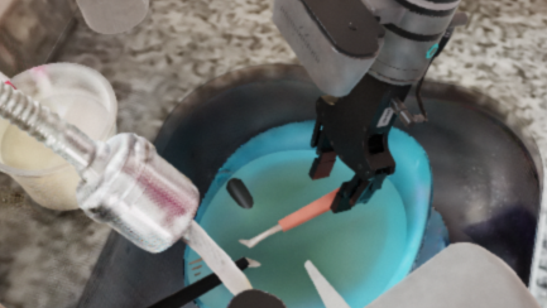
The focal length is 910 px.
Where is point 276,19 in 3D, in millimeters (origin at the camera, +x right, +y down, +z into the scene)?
(2, -92, 621)

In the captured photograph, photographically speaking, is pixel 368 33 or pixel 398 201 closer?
pixel 368 33

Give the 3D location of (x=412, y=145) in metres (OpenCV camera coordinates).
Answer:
(0.121, -0.007, 0.790)

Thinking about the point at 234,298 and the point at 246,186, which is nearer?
the point at 234,298

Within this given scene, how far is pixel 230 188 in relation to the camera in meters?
0.837

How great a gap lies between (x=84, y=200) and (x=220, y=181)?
41.5cm

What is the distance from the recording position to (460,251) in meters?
0.345

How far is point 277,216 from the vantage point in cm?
81.0

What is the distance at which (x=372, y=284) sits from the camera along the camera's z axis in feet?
2.437

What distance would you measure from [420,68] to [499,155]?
0.186 metres

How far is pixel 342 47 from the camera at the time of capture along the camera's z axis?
22.00 inches

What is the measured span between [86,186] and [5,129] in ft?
0.988

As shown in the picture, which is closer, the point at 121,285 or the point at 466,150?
the point at 121,285

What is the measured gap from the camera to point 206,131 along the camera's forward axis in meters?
0.834

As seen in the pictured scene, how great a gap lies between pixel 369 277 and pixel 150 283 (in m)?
0.186

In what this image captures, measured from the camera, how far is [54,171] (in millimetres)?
655

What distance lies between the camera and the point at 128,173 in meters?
0.429

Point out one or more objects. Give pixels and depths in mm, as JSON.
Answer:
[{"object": "flexible chrome tap", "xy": [138, 176], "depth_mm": 431}, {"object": "black handled knife", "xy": [196, 288], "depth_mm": 762}, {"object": "utensil", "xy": [326, 290], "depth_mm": 731}]
